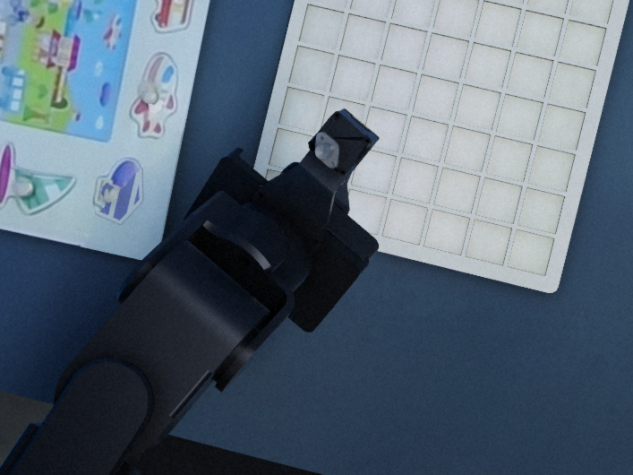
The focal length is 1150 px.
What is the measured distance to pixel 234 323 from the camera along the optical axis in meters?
0.58

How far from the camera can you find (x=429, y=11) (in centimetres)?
78.0

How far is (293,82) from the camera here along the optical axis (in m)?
0.79

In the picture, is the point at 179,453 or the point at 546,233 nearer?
the point at 546,233

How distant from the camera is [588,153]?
2.521ft

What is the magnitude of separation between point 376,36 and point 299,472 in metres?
0.64

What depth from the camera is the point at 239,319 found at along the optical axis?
579mm

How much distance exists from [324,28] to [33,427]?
13.92 inches

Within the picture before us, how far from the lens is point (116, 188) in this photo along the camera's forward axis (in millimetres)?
793

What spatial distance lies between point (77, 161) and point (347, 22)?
209 millimetres

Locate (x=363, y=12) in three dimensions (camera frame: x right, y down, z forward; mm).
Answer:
(32, -153, 783)

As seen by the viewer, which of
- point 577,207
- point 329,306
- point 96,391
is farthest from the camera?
point 577,207

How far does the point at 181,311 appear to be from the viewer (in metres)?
0.57

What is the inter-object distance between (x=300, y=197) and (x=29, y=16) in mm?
284

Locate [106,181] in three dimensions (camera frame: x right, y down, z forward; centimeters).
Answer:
(-14.5, -3.9, 79.4)

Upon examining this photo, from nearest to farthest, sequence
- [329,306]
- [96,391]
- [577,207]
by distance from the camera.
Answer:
[96,391]
[329,306]
[577,207]

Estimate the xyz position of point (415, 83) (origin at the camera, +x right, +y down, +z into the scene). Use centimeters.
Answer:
(6.7, -10.4, 77.8)

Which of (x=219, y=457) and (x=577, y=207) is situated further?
(x=219, y=457)

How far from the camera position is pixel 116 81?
0.79 meters

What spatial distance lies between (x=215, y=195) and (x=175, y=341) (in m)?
0.10

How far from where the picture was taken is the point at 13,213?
2.622 feet

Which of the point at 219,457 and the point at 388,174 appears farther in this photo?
the point at 219,457

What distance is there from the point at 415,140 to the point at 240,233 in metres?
0.21
